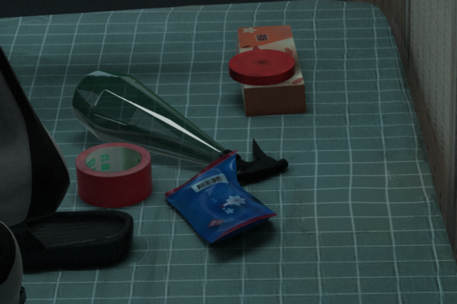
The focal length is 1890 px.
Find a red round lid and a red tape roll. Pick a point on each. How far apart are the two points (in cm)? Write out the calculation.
Red round lid: at (261, 68), depth ≈ 271.8 cm
Red tape roll: at (116, 171), depth ≈ 256.5 cm
Offset in the image plane ≈ 25.2 cm
Depth offset = 271.8 − 256.5 = 15.3 cm
Distance = √(offset in the image plane² + depth offset²) = √(25.2² + 15.3²) = 29.5 cm
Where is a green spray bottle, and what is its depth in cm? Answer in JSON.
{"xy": [147, 117], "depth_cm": 258.4}
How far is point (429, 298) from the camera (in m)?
2.25
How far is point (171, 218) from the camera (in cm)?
246.1
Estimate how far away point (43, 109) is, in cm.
277.3
